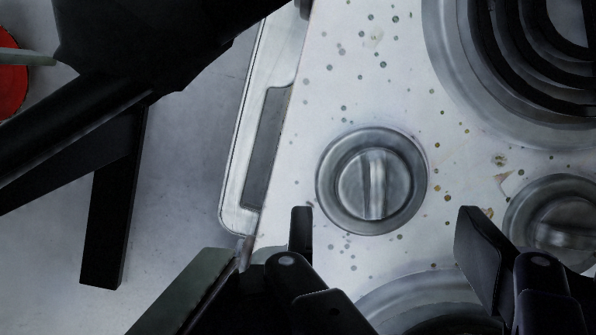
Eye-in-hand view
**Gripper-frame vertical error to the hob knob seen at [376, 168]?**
Up: 1.3 cm

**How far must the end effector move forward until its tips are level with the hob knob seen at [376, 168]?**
2.5 cm

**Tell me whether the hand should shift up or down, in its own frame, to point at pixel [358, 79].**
Up

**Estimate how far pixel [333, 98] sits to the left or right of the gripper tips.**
Left: 1.7 cm

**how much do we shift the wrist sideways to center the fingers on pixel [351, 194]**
Left: 0.8 cm

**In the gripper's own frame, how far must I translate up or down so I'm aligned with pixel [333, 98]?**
Up: 3.9 cm

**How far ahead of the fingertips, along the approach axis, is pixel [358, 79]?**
5.0 cm

